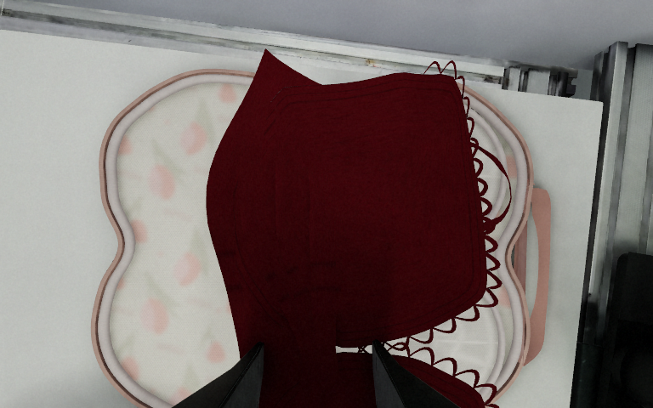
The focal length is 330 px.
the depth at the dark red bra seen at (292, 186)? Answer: 6.0 in
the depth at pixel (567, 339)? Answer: 12.3 in
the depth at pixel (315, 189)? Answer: 5.9 in
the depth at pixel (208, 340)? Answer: 12.0 in
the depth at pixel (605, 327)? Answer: 12.4 in
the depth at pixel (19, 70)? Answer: 13.7 in
